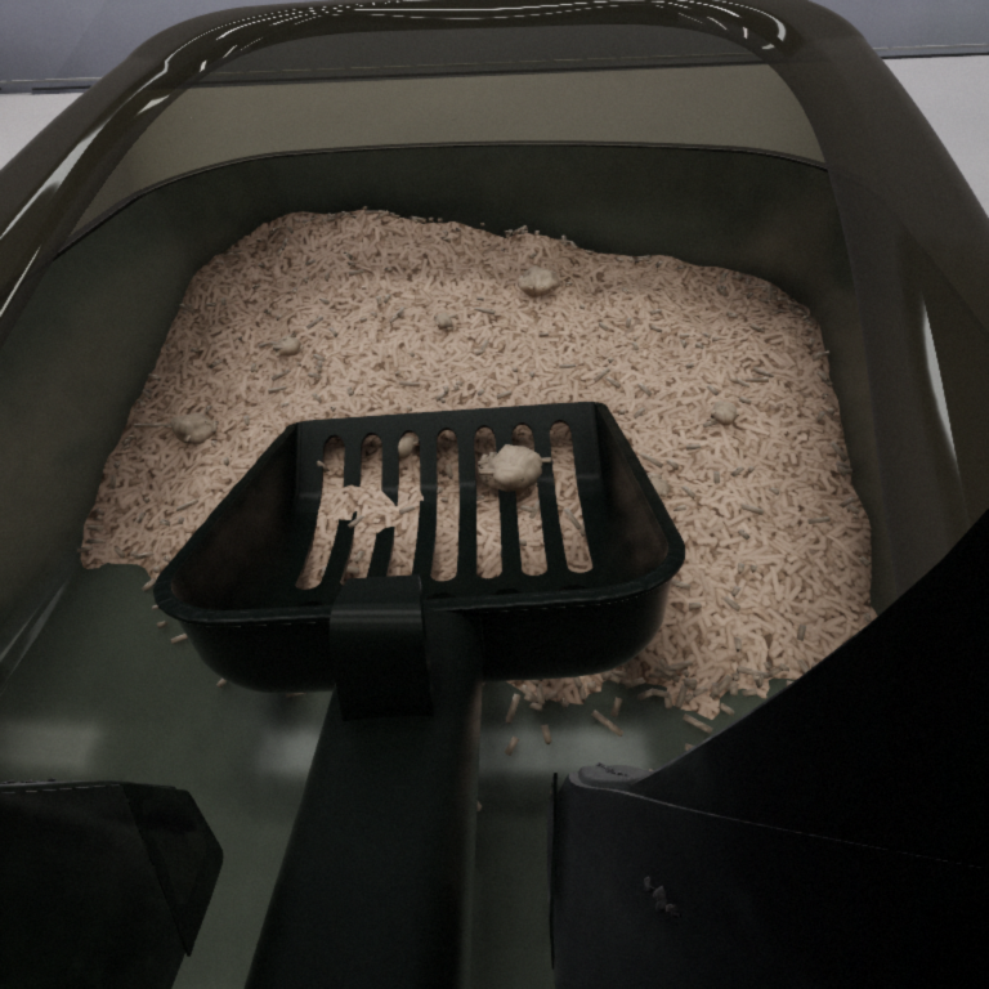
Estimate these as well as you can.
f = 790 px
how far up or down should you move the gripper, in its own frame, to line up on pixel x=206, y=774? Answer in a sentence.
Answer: It's 5.8cm down in the gripper's frame.
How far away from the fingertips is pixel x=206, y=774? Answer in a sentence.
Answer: The fingertips are 10.1cm from pixel x=206, y=774.
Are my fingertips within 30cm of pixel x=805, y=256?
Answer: Yep
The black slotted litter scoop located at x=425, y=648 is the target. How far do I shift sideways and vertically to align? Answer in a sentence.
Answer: Shift it 0.5cm to the right and 0.9cm up.
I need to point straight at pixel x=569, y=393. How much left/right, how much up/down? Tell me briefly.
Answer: About 3.9cm to the right and 0.1cm up.
